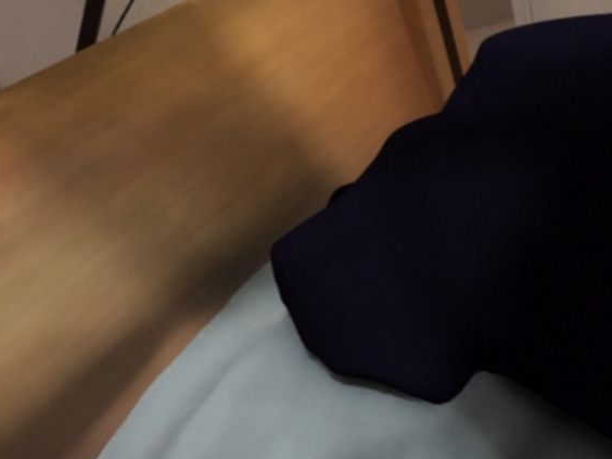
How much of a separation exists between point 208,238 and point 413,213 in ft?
0.449

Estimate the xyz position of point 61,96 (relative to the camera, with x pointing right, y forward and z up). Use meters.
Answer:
(-0.115, 0.236, 0.063)

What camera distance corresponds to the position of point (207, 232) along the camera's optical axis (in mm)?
297

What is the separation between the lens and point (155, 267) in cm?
27.4

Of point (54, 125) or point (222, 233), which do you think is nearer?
point (54, 125)

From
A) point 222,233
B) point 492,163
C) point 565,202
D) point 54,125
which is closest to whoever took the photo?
point 565,202

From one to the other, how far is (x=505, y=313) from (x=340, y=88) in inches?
9.85

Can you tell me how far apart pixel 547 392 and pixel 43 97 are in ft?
0.794

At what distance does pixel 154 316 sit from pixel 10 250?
0.263 feet

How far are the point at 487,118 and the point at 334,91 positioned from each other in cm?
18.1

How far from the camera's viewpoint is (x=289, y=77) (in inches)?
13.28

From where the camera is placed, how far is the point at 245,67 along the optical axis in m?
0.311

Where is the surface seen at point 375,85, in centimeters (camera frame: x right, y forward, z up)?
(5.8, 40.6, 11.9)

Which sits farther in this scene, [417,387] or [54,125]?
[54,125]

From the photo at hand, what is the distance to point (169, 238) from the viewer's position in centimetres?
27.9

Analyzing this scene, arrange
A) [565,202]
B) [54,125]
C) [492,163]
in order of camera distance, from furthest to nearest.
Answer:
[54,125] → [492,163] → [565,202]

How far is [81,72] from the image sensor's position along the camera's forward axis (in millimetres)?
242

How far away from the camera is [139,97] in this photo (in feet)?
0.864

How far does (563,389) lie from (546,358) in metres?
0.011

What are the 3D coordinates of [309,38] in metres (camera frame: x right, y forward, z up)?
(0.003, 0.349, 0.135)

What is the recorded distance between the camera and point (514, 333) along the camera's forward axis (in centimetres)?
16.7

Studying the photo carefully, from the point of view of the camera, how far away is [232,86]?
305 mm
